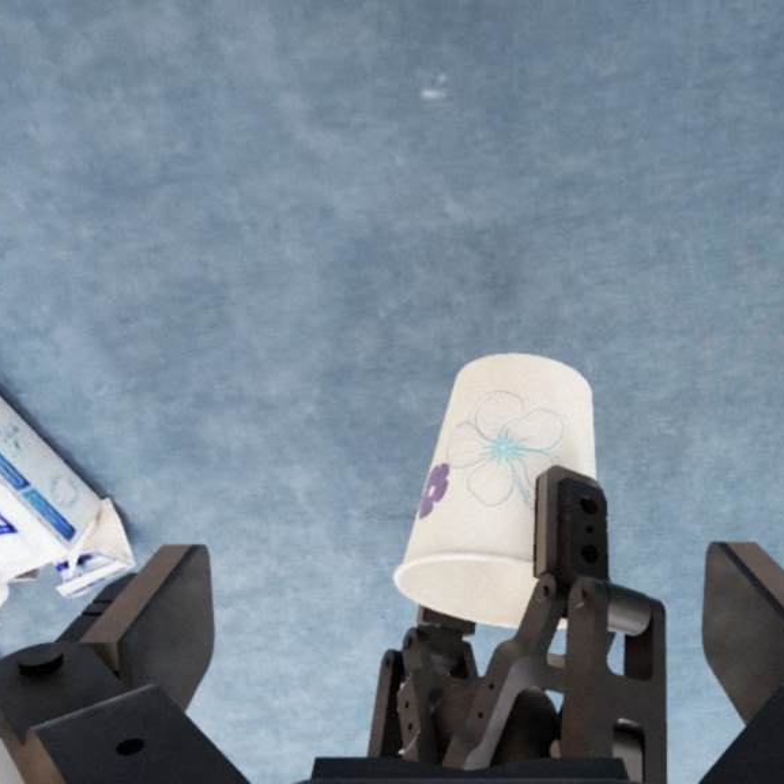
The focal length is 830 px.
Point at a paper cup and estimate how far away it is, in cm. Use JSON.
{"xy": [479, 501], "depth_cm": 27.0}
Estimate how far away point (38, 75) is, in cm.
35.7
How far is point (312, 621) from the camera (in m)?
0.542
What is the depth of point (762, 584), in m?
0.121
